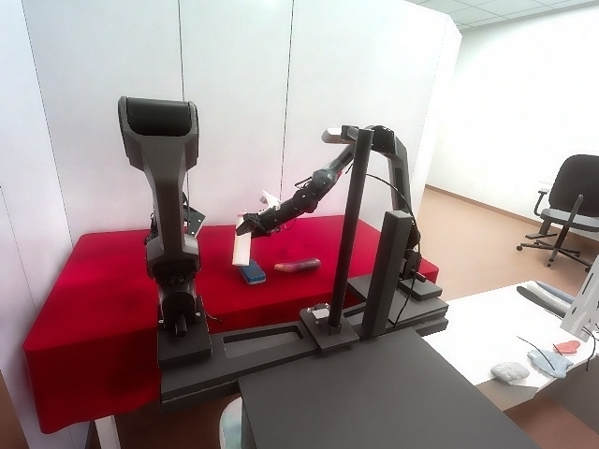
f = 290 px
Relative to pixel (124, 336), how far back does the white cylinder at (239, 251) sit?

about 8.7 inches

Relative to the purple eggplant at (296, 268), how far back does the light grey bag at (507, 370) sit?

about 7.0 inches

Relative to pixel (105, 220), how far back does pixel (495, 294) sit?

about 24.1 inches

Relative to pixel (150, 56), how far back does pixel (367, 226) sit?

about 17.5 inches

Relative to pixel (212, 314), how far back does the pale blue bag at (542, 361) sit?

about 18.5 inches

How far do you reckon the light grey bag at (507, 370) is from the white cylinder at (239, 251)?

about 43.8 inches

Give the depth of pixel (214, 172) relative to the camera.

about 47.6 inches

